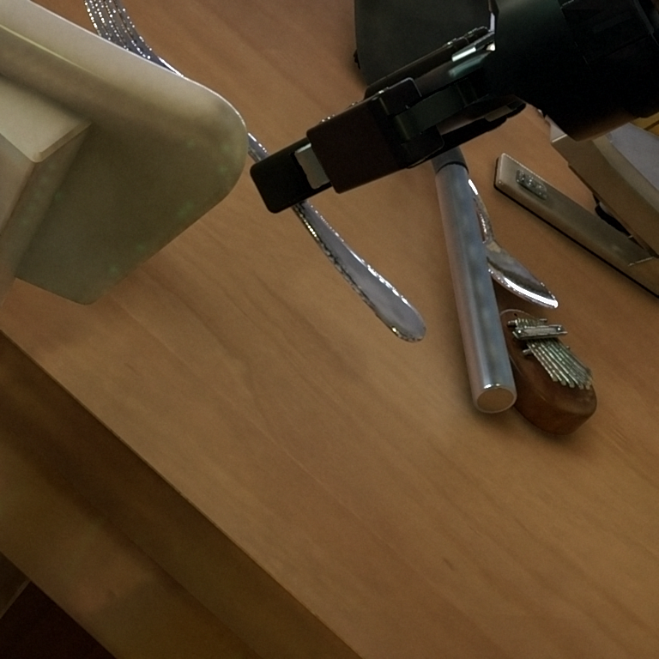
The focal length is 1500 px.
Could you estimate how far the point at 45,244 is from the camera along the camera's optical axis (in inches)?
18.12

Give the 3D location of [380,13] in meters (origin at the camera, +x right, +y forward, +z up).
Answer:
(0.031, 0.899, 0.189)

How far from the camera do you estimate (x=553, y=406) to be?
0.732 m

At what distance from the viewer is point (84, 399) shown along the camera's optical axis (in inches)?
22.52

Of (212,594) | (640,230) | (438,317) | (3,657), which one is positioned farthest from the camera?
(3,657)

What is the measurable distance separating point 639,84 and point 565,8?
3.6 cm

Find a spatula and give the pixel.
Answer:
[489,388]

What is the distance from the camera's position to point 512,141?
0.951m

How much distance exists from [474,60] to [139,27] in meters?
0.308

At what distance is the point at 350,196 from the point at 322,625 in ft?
0.942

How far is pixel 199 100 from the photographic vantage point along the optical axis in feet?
1.371

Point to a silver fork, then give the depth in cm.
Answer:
(382, 307), 59.9 cm

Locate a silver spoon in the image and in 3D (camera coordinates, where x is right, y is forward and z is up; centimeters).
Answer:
(510, 280), at (9.8, 81.9, 2.7)

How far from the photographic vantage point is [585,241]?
902mm

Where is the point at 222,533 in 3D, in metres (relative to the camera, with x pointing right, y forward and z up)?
(-0.040, 0.568, -0.077)

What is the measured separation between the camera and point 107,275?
1.535ft

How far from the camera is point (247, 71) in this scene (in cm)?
81.4

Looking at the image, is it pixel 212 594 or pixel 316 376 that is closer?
pixel 212 594

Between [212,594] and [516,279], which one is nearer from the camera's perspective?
[212,594]

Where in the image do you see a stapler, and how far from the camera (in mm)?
(530, 194), 899 mm

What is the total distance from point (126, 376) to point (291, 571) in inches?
3.97
